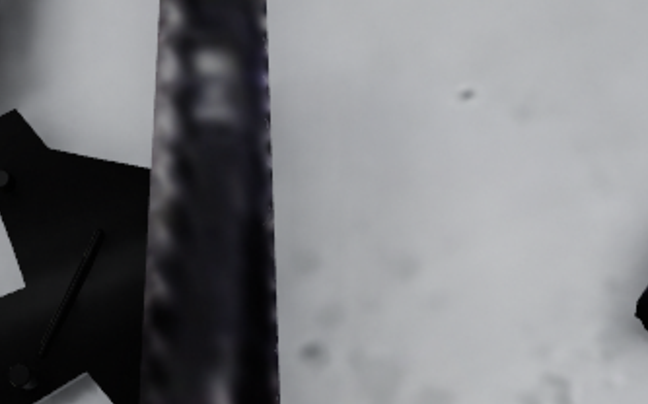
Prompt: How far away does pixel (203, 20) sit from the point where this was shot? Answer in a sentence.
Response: The camera is separated from pixel (203, 20) by 104 millimeters.

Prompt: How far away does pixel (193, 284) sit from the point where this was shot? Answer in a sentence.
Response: The camera is separated from pixel (193, 284) by 93 millimeters.

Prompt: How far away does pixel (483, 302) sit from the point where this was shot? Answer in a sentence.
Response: The camera is separated from pixel (483, 302) by 132 millimeters.

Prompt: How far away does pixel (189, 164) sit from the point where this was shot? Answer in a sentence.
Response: The camera is separated from pixel (189, 164) by 98 millimeters.

